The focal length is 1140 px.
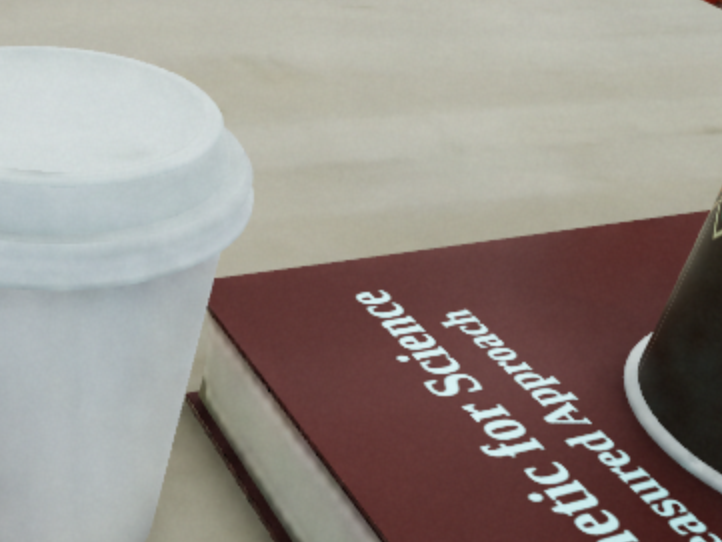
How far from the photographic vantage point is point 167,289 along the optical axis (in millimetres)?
210

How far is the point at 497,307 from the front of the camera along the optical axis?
1.011 feet

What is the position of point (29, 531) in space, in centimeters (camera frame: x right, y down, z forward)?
(-7.0, 5.5, 23.2)

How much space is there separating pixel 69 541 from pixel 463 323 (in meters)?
0.12

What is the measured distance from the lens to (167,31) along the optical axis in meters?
0.58

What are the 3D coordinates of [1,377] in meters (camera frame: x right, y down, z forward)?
(-0.067, 0.020, 0.206)

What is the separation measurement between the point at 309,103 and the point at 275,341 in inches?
10.33

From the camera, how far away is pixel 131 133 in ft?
0.71

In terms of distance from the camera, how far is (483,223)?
1.444 ft

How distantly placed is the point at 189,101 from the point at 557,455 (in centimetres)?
11.0

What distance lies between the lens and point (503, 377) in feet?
0.91

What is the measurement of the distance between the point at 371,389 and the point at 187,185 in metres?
0.08

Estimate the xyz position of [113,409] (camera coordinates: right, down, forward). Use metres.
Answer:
(-0.049, 0.027, 0.219)

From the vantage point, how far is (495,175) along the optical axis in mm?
481

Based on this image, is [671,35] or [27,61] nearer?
[27,61]

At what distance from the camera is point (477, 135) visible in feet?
1.70

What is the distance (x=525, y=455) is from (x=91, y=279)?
0.11 meters

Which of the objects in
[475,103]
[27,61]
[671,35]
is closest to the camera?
[27,61]

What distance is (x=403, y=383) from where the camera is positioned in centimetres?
26.9

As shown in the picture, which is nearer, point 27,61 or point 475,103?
point 27,61

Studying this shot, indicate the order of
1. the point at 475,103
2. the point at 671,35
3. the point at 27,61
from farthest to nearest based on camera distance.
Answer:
1. the point at 671,35
2. the point at 475,103
3. the point at 27,61
